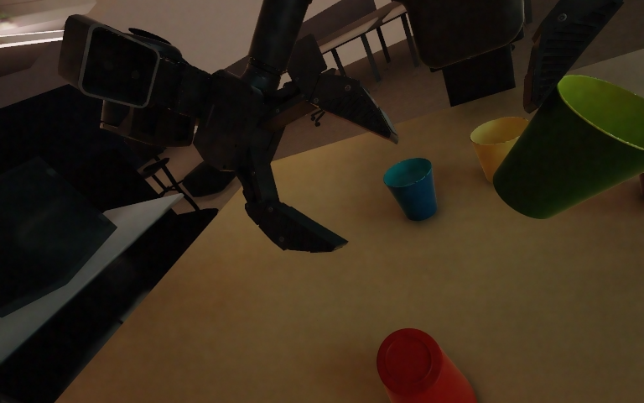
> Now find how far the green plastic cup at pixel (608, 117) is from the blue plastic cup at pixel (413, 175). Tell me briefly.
roughly 11 inches
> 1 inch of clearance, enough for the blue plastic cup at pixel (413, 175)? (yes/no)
no
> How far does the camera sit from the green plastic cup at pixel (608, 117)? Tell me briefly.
I'd estimate 8 inches.
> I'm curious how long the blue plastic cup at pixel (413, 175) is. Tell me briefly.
around 4 inches
